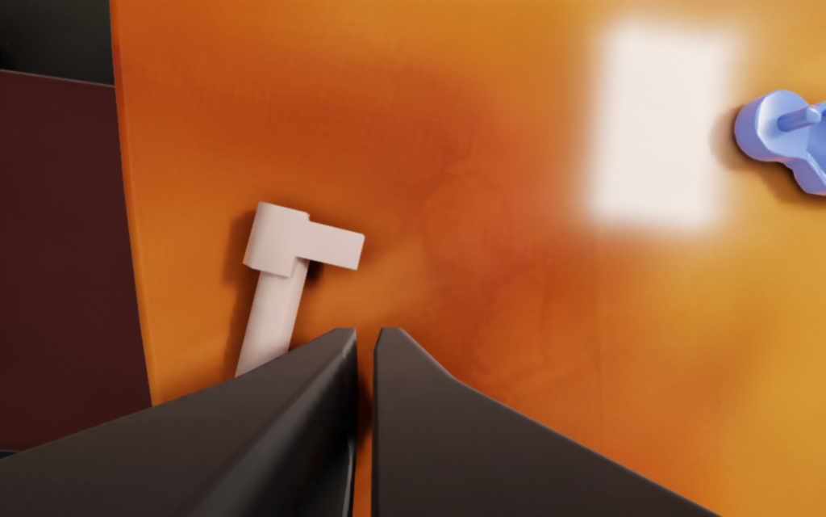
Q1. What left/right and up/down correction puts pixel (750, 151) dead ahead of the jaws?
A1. 2.4 in right and 1.0 in up

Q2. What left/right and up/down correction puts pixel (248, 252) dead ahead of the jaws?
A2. 0.7 in left and 0.6 in up

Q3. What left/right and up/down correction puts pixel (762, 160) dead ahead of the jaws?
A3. 2.5 in right and 0.9 in up

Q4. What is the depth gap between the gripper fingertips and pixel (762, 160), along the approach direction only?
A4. 1.0 in

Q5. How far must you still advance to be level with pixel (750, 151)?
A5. 1.0 in

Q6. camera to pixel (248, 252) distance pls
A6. 3.6 in

